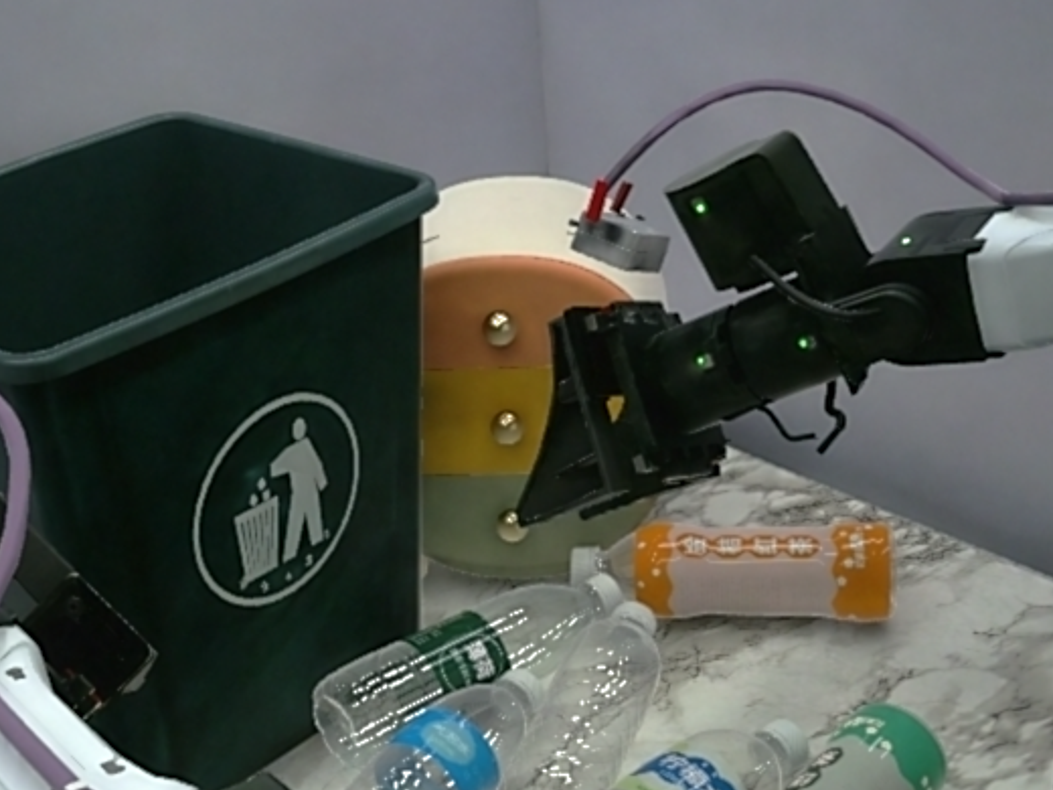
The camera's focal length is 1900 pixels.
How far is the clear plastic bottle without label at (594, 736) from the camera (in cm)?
114.4
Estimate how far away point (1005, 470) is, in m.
1.400
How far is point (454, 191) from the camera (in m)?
1.399
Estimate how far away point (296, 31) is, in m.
1.431
